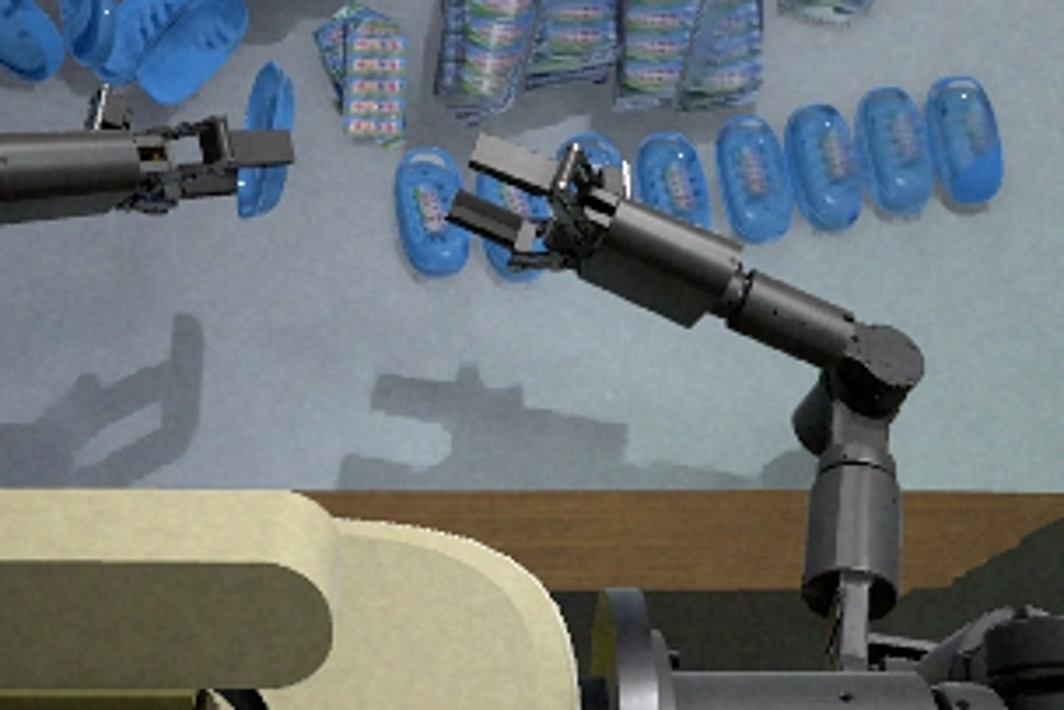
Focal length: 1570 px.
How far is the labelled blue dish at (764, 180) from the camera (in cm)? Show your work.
Actual span ≈ 11.1 cm
Opposite edges: (740, 115), (766, 244)
Span in pixels = √((766 - 740)² + (244 - 115)²) = 132 px
Depth = focal length · actual span / span in pixels = 1570 · 11.1 / 132 = 132.0 cm
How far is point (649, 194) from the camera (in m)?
1.29
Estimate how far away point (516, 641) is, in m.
0.59
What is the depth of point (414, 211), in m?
1.28
